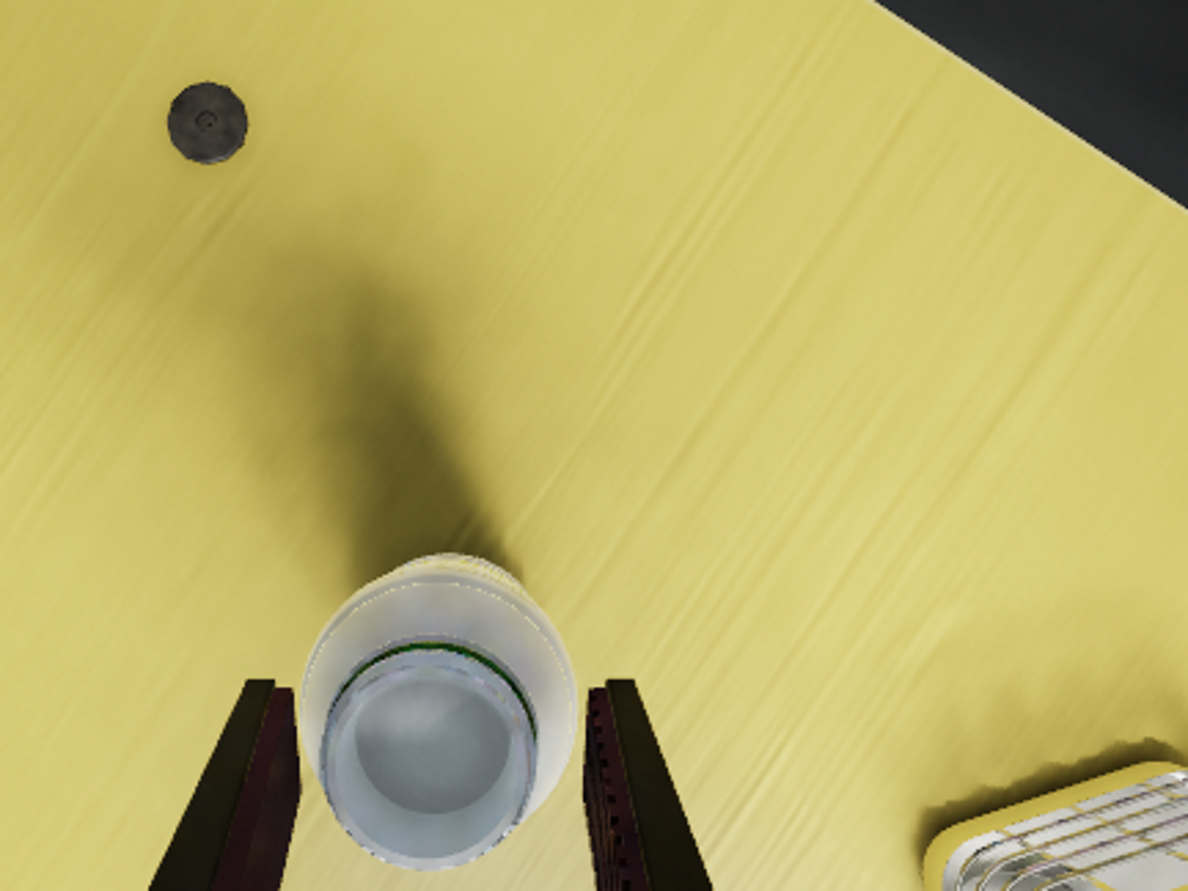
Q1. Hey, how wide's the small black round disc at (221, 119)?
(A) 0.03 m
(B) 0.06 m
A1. A

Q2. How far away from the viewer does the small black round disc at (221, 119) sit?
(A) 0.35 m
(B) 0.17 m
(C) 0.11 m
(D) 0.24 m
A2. A

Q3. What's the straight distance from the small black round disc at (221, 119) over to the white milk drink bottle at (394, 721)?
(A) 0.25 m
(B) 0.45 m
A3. A

